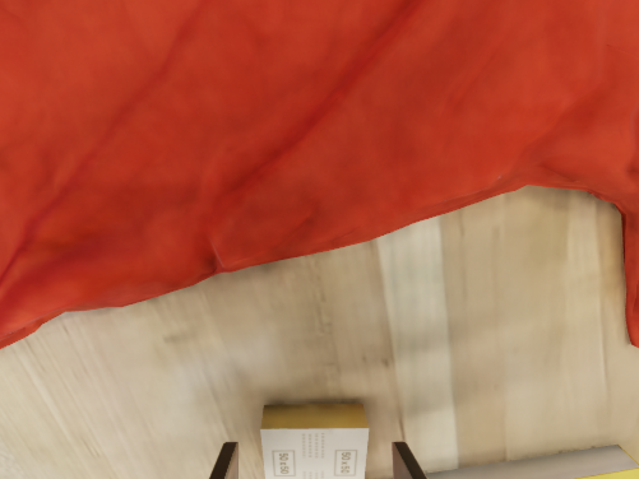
Operator: Compute the depth of the spot at pixel (130, 291) in camera coordinates.
Robot: Estimated at 107 mm.
Operator: The spot at pixel (429, 277) from the spot at pixel (499, 10), distance?
Robot: Estimated: 93 mm.
Operator: Which object, the spot at pixel (499, 10) or the spot at pixel (429, 277), has more distance to the camera?
Robot: That's the spot at pixel (429, 277).
Operator: Say the depth of the spot at pixel (69, 106).
Robot: It's 83 mm away.
Operator: How far back from the lens is the spot at pixel (191, 97)?
Robot: 85 mm or so.
Operator: What depth does the camera see the spot at pixel (54, 78) at?
Robot: Roughly 83 mm.
Operator: what depth is the spot at pixel (153, 172) at
Robot: Close to 97 mm.
